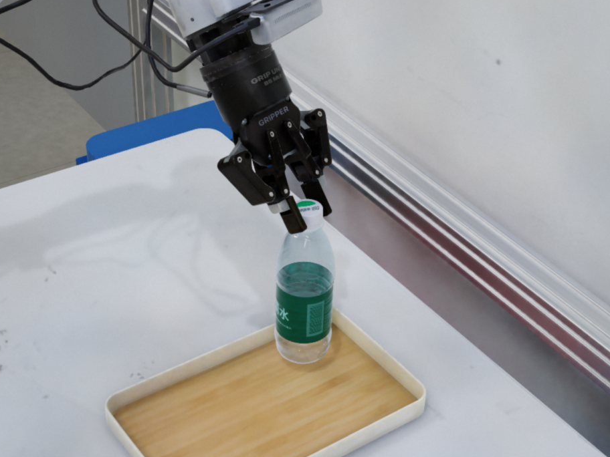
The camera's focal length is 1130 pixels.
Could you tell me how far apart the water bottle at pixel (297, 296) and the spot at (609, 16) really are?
~0.47 m
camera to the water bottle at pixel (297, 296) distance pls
~1.16 m
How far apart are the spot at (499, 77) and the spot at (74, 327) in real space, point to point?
~0.62 m
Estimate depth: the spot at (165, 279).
~1.38 m
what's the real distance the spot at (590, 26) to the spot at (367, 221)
~0.62 m
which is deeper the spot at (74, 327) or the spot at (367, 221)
The spot at (367, 221)
